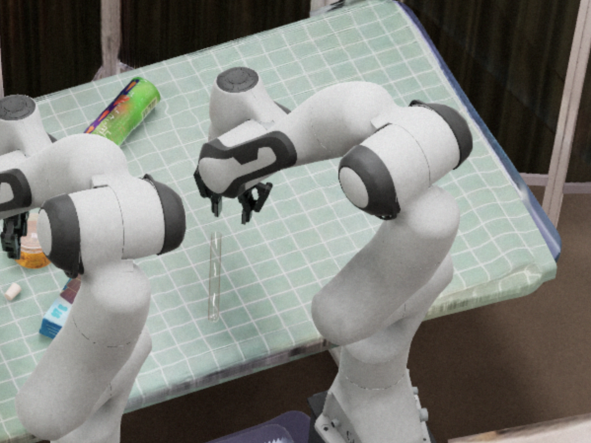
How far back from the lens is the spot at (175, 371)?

14.4 ft or so.

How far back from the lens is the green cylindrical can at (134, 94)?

15.5 ft or so.

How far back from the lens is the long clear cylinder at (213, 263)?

14.9 ft or so.

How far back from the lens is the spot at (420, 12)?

16.8 ft or so.

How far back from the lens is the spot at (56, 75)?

17.3 ft or so.

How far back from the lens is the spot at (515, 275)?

15.0 ft or so.

